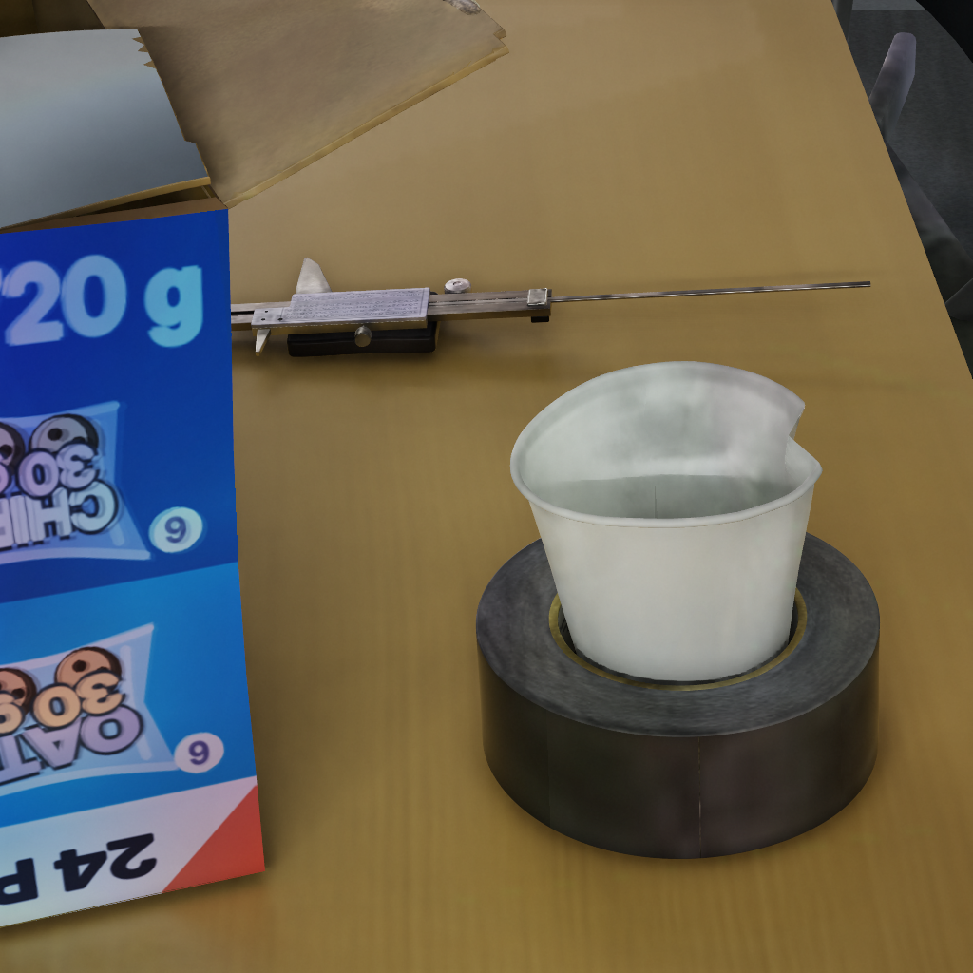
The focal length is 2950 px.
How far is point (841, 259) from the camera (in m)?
1.21
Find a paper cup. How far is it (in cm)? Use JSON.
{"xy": [648, 557], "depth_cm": 86.4}
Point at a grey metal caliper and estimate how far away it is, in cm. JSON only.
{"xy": [363, 318], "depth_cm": 115.3}
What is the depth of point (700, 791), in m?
0.88
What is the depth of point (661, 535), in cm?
85.7
